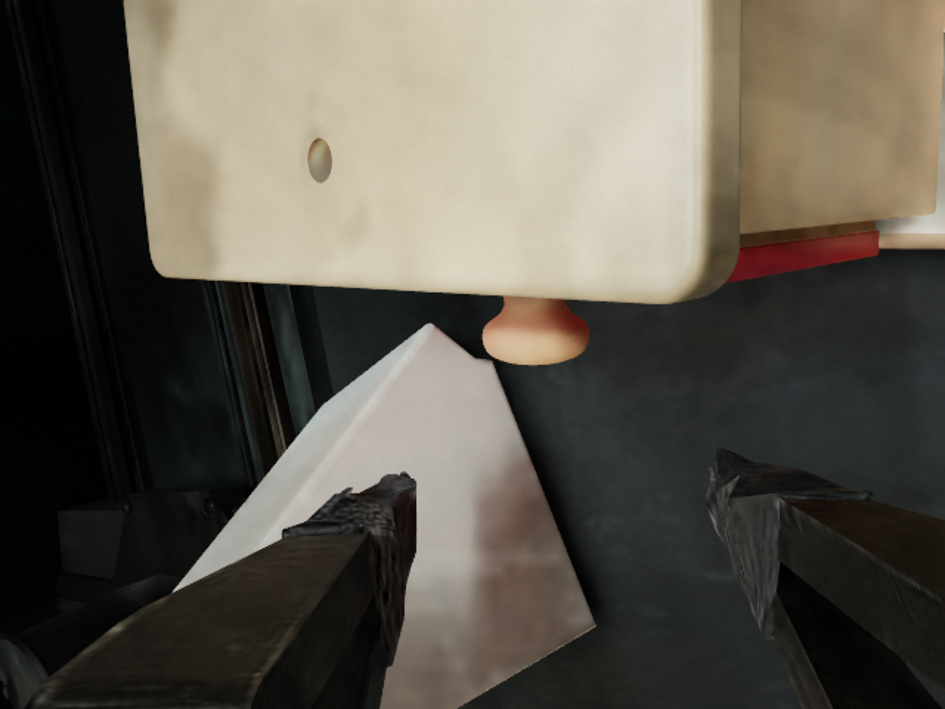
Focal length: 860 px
end effector tip to the spot at (x=390, y=370) distance	11.9 cm
Up/down to aim the gripper at the spot at (x=858, y=104) (camera frame)	Up
the spot at (x=858, y=104) side-to-side offset from the fingertips	Right by 5.0 cm
claw tip to the spot at (x=775, y=395) distance	9.2 cm
